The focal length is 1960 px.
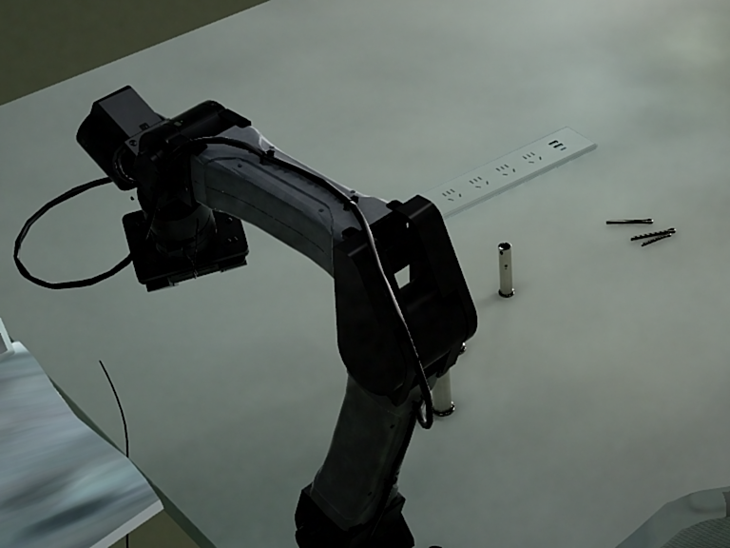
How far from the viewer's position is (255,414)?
6.677 feet

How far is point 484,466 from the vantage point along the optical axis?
1942 mm

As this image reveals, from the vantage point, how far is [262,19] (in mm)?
2747

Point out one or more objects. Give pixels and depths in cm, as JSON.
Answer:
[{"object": "long white strip", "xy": [465, 186], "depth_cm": 234.9}, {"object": "silver metal pin", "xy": [506, 263], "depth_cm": 214.3}]

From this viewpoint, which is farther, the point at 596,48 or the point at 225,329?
the point at 596,48

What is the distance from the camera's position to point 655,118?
96.61 inches

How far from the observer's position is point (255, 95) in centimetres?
257.4

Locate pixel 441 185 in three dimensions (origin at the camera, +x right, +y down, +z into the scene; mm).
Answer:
(92, -106, 2355)

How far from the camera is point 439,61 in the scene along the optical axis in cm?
261.2

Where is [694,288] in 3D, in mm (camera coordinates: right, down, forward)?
(362, 16, 2157)

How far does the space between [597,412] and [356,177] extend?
0.534m

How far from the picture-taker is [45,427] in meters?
1.763

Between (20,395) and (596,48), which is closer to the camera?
(20,395)

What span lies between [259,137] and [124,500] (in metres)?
0.354

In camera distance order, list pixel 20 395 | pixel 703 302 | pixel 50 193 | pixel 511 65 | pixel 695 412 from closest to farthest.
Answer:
pixel 20 395 < pixel 695 412 < pixel 703 302 < pixel 50 193 < pixel 511 65

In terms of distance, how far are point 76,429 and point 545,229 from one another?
717 mm

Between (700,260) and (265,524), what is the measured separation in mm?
617

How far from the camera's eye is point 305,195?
4.934 ft
